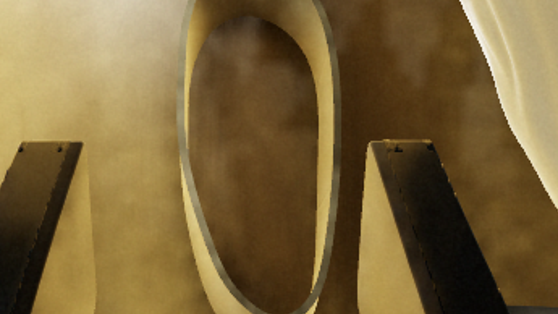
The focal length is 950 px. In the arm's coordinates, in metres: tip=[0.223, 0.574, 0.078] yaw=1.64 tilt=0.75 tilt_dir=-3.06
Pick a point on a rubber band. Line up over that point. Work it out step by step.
Rubber band: at (277, 2)
Spot straight below the gripper: (229, 261)
Error right in the picture ≈ 0.008 m
Error up in the picture ≈ 0.040 m
Picture right, in the arm's axes = (cos(yaw), sin(yaw)) = (cos(1.64), sin(1.64)) = (-0.069, 0.998)
Picture up, in the arm's axes = (-sin(yaw), cos(yaw)) = (-0.998, -0.069)
Move = error right × picture right + error up × picture up = 0.008 × (-0.069, 0.998) + 0.040 × (-0.998, -0.069) = (-0.040, 0.005) m
New position = tip + move = (0.223, 0.574) + (-0.040, 0.005) = (0.183, 0.579) m
Distance to move = √((-0.040)² + 0.005²) = 0.040 m
Lined up already (within 0.02 m)? 0.040 ≥ 0.02, so no
